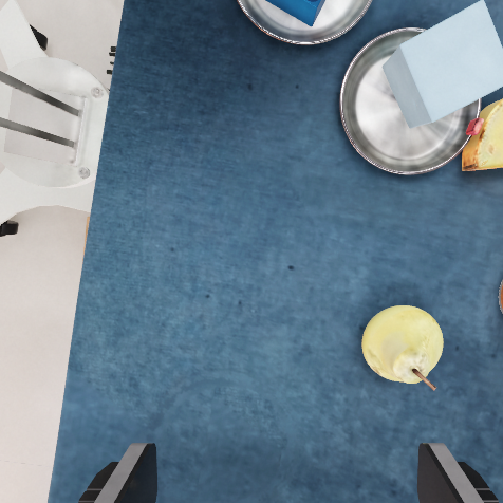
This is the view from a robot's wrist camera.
tool-frame move to the light blue cube at (x=462, y=43) ... Right 14 cm, up 21 cm and forward 18 cm
the yellow pear at (x=396, y=343) approach depth from the fingertips ... 19 cm
Wrist-cam up/down from the tool axis toward the spot at (x=264, y=257) ... Up
fingertip offset to the yellow wedge at (x=497, y=146) ... Right 20 cm, up 14 cm and forward 23 cm
jaw tip to the spot at (x=206, y=229) distance ... 27 cm
tool tip to the spot at (x=377, y=51) ... 35 cm
